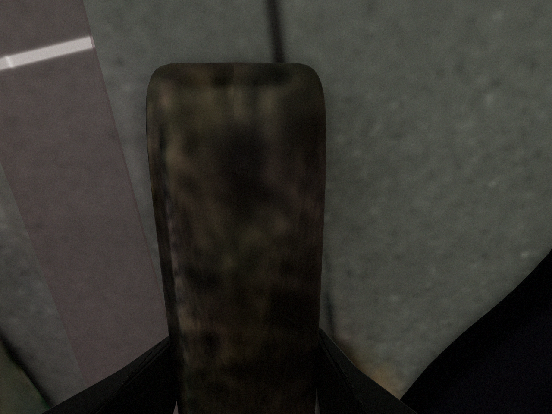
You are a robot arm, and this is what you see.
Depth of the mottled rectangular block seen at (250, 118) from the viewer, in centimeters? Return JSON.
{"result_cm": 7.7}
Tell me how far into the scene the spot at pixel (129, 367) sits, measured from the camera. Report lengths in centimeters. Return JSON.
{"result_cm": 8.3}
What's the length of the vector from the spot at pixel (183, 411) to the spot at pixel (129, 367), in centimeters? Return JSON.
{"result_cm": 3.6}
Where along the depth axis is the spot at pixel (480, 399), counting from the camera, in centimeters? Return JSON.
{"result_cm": 14.0}
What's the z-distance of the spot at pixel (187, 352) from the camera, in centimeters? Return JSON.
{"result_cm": 9.7}
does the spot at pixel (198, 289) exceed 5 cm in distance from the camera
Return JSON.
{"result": true}
